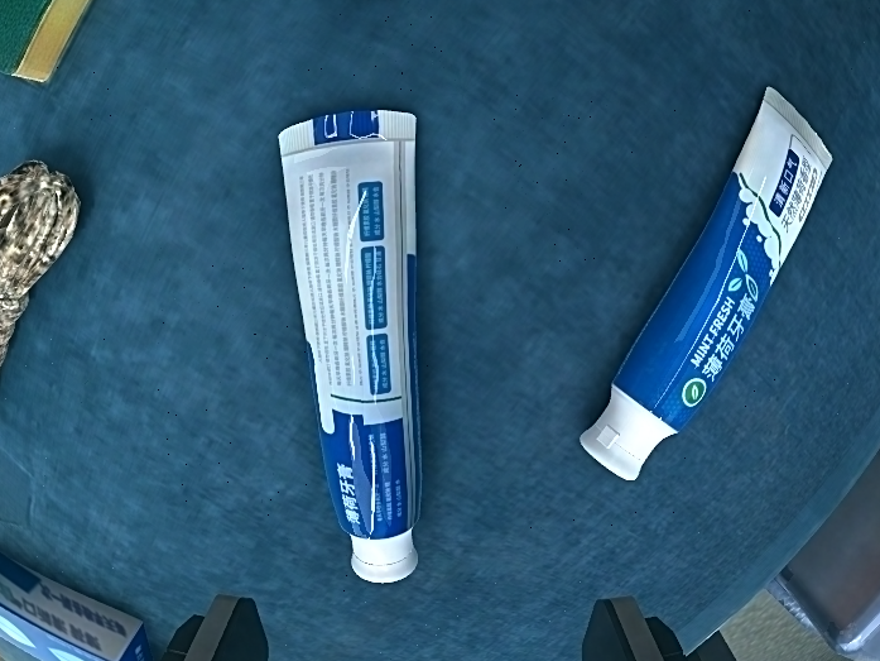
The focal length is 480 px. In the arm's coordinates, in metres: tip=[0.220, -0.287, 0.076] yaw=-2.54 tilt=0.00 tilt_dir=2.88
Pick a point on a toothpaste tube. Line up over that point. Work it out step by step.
Toothpaste tube: at (794, 169)
Where the gripper would land: (426, 395)
Offset right in the image ≈ 0.164 m
Offset up in the image ≈ 0.110 m
Image right, in the arm's axes = (cos(yaw), sin(yaw)) = (cos(-2.54), sin(-2.54)) = (-0.824, -0.566)
Image up, in the arm's axes = (-sin(yaw), cos(yaw)) = (0.566, -0.824)
Move = offset right × image right + offset up × image up = 0.164 × (-0.824, -0.566) + 0.110 × (0.566, -0.824) = (-0.073, -0.183) m
New position = tip + move = (0.220, -0.287) + (-0.073, -0.183) = (0.147, -0.470) m
Length of the move = √((-0.073)² + (-0.183)²) = 0.197 m
Lined up before the move (within 0.02 m)? 0.197 ≥ 0.02, so no
